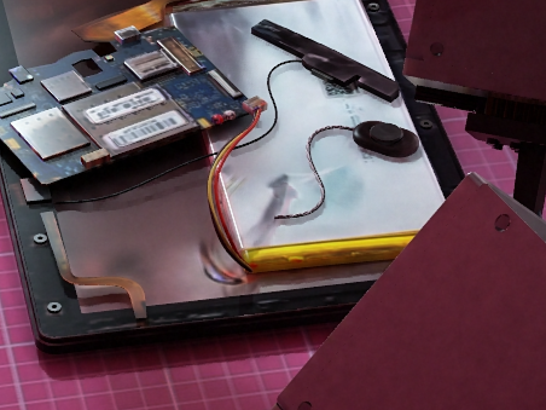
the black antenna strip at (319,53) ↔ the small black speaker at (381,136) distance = 6.0 centimeters
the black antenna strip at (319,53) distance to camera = 104.8 centimeters
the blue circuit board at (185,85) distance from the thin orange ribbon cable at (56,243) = 10.5 centimeters
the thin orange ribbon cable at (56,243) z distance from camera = 95.2 centimeters
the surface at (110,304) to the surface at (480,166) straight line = 16.4 centimeters
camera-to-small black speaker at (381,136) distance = 100.3 centimeters
